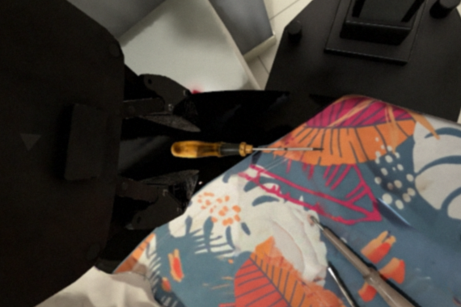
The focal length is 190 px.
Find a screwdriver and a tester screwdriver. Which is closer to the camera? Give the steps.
Screwdriver: at (185, 146), depth: about 21.8 cm
Tester screwdriver: at (404, 306), depth: about 15.0 cm
Compare the depths: 15.0 < 21.8
Closer: tester screwdriver
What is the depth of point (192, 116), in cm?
16.8
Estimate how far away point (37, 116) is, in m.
0.047
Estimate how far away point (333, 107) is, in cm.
19.1
